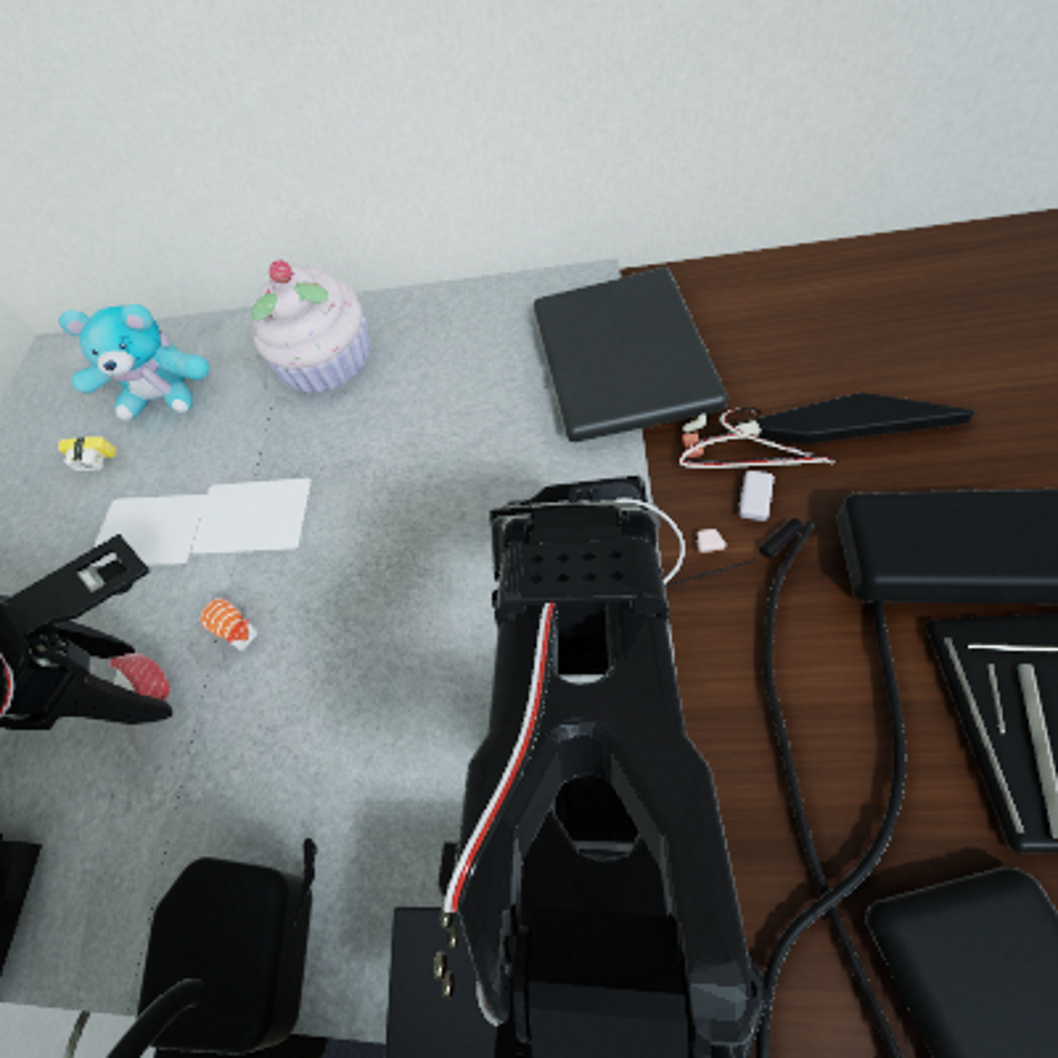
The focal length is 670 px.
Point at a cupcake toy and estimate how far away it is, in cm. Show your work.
Position in the image: (310, 302)
Opposite edges: (254, 306), (369, 354)
Span in the image = √((369 − 254)² + (354 − 306)²) = 125 px
Physical span ≈ 10.1 cm
Depth = focal length × physical span / span in the image = 670 × 10.1 / 125 = 54.1 cm
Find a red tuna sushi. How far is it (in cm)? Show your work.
Position in the image: (136, 670)
Opposite edges: (108, 661), (168, 685)
Span in the image = √((168 − 108)² + (685 − 661)²) = 65 px
Physical span ≈ 4.0 cm
Depth = focal length × physical span / span in the image = 670 × 4.0 / 65 = 41.2 cm
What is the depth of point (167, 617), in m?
0.481
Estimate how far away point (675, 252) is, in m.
0.588
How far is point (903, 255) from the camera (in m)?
0.517
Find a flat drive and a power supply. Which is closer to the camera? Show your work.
Flat drive: at (649, 353), depth ≈ 49.2 cm
Power supply: at (993, 546), depth ≈ 35.9 cm
Comparison: 35.9 < 49.2
Closer to the camera: power supply
